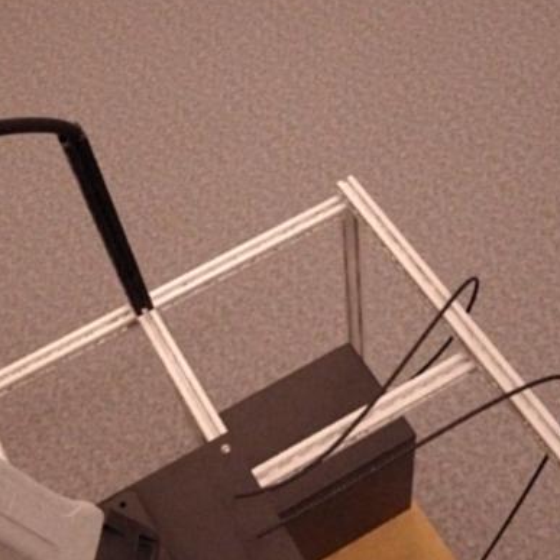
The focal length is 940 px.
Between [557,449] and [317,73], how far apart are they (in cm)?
132.5

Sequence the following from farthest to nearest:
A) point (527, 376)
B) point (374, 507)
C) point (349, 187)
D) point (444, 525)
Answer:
1. point (527, 376)
2. point (444, 525)
3. point (374, 507)
4. point (349, 187)

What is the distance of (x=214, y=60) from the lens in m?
2.057

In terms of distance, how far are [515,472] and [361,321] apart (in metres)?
0.435

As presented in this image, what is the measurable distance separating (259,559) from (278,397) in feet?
1.382

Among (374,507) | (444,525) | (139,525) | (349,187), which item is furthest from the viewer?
(444,525)

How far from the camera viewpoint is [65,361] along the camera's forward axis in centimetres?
96.1

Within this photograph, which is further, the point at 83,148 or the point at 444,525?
the point at 444,525

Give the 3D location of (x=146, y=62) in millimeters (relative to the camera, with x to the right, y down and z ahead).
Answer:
(-293, -477, 2073)

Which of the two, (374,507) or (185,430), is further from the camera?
(185,430)

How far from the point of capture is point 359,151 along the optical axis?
1.876 metres

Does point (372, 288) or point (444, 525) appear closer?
point (444, 525)

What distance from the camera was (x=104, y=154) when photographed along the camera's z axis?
1.938m

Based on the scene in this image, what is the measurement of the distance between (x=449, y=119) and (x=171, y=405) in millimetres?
805

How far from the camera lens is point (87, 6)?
219.6 centimetres

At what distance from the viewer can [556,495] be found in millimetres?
1458

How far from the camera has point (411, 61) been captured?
1996mm

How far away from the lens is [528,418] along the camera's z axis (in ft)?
2.773

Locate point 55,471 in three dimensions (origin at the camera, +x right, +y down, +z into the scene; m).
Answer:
(-0.376, 0.321, 1.557)

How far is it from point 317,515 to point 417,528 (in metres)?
0.234

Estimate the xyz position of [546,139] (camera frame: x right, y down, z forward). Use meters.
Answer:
(0.513, -0.270, 1.846)

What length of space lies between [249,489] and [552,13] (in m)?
1.540

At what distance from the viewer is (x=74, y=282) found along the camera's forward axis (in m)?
1.766
